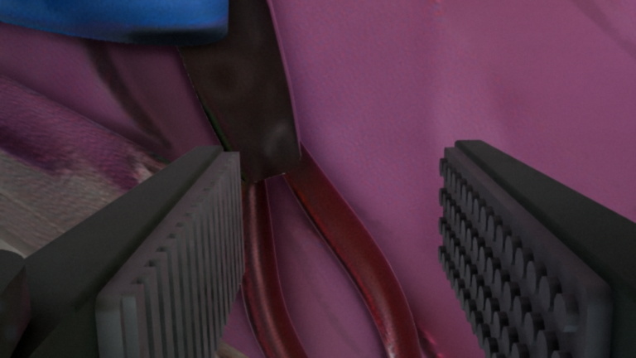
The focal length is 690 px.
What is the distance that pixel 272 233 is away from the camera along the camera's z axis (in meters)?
0.221

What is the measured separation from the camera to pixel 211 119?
0.665 feet

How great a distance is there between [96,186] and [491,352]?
0.425 ft

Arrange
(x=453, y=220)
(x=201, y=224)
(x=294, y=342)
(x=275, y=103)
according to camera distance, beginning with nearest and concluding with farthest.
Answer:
(x=201, y=224), (x=453, y=220), (x=275, y=103), (x=294, y=342)

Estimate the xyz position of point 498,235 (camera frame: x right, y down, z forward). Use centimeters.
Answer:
(2.0, 0.6, 7.7)

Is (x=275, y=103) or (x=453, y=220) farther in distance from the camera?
(x=275, y=103)

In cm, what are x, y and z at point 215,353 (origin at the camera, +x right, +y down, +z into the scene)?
(-2.2, 3.8, 15.0)

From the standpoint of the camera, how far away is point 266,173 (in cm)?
20.8

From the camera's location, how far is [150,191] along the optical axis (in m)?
0.085

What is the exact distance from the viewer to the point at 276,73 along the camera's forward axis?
0.650 feet

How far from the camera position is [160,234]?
7.0 cm

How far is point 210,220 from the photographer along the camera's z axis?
89 millimetres

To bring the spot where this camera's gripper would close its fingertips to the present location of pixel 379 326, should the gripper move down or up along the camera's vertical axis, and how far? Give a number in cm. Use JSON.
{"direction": "down", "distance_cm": 4.3}

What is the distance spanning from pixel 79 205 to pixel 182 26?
5.5 cm

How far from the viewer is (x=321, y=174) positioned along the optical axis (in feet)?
0.695

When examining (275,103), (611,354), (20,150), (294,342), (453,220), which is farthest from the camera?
(294,342)

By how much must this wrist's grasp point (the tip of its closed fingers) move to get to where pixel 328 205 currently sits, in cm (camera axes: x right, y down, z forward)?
(-0.1, 0.2, 9.2)

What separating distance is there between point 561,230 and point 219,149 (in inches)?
2.59

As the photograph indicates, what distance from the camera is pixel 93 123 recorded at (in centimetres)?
21.4

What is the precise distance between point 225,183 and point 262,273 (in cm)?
12.2

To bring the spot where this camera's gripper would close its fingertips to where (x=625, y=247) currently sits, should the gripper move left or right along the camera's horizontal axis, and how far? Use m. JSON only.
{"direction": "right", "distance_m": 0.023}

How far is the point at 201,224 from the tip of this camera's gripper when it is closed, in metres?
0.040

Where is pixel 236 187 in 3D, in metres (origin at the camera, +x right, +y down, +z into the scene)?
(-0.014, 0.001, 0.114)

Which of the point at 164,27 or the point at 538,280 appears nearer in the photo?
the point at 538,280

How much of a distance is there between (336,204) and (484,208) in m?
0.130

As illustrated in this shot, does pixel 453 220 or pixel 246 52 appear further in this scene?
pixel 246 52

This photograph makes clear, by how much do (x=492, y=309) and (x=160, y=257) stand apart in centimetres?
4.0
